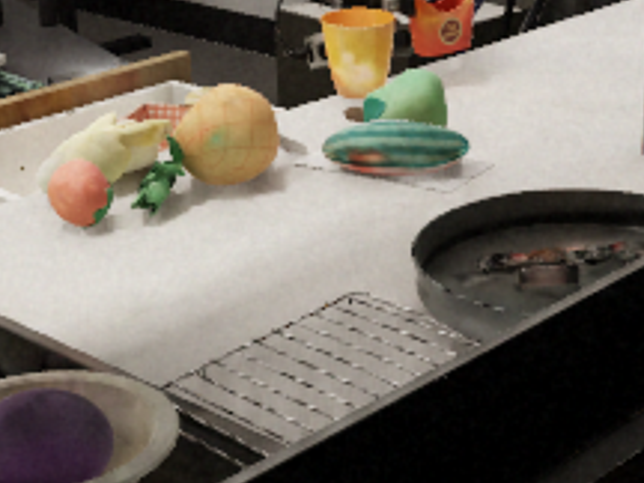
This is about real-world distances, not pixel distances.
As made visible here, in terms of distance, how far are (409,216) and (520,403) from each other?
0.46 m

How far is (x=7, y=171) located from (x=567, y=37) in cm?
67.9

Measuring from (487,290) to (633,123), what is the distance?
45.5 centimetres

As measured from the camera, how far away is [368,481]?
0.81 meters

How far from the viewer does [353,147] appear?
1.41 m

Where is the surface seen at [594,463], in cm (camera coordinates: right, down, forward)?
(17.1, 14.0, 97.0)

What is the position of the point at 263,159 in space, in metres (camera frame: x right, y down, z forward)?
(-0.052, -0.074, 1.410)

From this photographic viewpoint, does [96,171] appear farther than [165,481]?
Yes

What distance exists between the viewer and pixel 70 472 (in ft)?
2.88

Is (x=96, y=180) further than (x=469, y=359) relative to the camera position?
Yes

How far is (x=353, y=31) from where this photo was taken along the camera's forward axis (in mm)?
1613

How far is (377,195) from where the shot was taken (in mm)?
1386

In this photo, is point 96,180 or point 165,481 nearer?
point 165,481

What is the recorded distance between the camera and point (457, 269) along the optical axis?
1.21m

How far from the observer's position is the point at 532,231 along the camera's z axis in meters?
1.27

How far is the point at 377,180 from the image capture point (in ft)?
4.67

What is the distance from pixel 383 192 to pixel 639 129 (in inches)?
11.97

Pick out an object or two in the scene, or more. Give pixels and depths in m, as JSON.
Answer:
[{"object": "orange pineapple toy", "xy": [231, 153], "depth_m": 1.381}]
